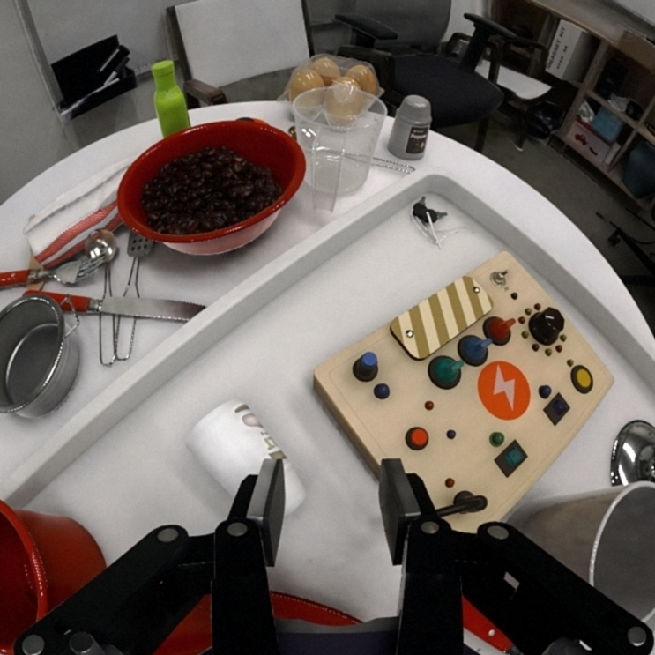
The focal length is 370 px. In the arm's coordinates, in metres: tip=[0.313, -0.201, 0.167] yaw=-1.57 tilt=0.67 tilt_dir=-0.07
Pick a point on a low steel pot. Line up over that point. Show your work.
Low steel pot: pixel (19, 359)
Spot straight below the gripper: (321, 488)
Error right in the picture: about -0.265 m
Error up in the picture: about 0.078 m
Picture right, in the arm's axes = (cos(yaw), sin(yaw)) = (cos(-1.57), sin(-1.57)) = (0.001, -1.000)
Picture up, in the arm's axes = (-sin(yaw), cos(yaw)) = (1.000, 0.001)
Move = error right * picture right + error up * picture up = -0.265 * (0.001, -1.000) + 0.078 * (1.000, 0.001) = (0.078, 0.265) m
New position = tip + move = (0.313, -0.201) + (0.078, 0.265) = (0.391, 0.064) m
Distance to move = sqrt(0.078^2 + 0.265^2) = 0.276 m
Lined up already (within 0.02 m)? 0.276 >= 0.02, so no
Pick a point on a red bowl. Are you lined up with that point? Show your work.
Red bowl: pixel (274, 156)
Spot straight below the gripper: (321, 488)
Error right in the picture: about -0.048 m
Error up in the picture: about 0.276 m
Picture right, in the arm's axes = (cos(yaw), sin(yaw)) = (cos(-1.57), sin(-1.57)) = (0.001, -1.000)
Picture up, in the arm's axes = (-sin(yaw), cos(yaw)) = (1.000, 0.001)
Move = error right * picture right + error up * picture up = -0.048 * (0.001, -1.000) + 0.276 * (1.000, 0.001) = (0.276, 0.048) m
New position = tip + move = (0.313, -0.201) + (0.276, 0.048) = (0.589, -0.153) m
Distance to move = sqrt(0.276^2 + 0.048^2) = 0.280 m
Lined up (within 0.02 m)? 0.280 >= 0.02, so no
